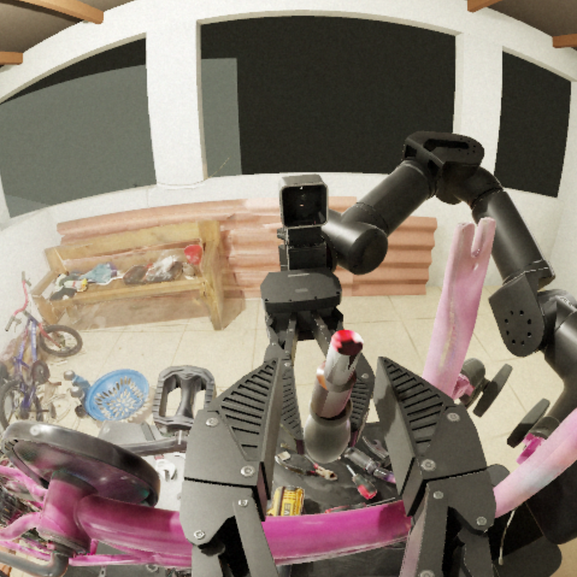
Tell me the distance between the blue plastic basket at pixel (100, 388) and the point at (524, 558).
About 91.2 inches
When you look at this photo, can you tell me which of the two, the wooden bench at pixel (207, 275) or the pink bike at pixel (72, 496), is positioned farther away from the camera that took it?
The wooden bench
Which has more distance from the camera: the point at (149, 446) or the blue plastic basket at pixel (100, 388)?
The blue plastic basket at pixel (100, 388)
